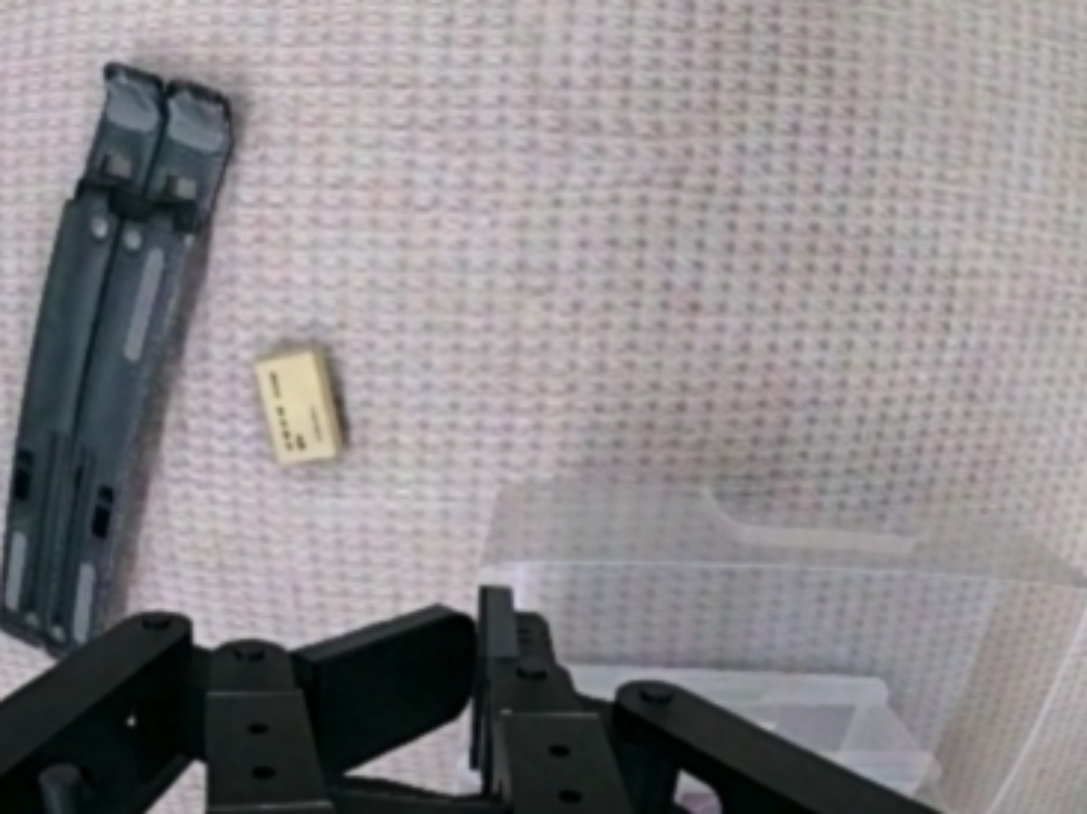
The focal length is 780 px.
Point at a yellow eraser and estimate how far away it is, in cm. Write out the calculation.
Position in the image: (301, 399)
Endpoints: (286, 351), (311, 460)
Span in the image = sqrt((311 - 286)**2 + (460 - 351)**2) = 112 px
Physical span ~ 4.4 cm
Distance from the camera = focal length * physical span / span in the image = 780 * 4.4 / 112 = 30.6 cm
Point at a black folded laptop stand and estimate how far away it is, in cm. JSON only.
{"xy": [87, 369], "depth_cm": 28.8}
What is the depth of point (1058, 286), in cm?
28.5
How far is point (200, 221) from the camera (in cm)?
27.8
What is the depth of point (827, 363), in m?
0.300
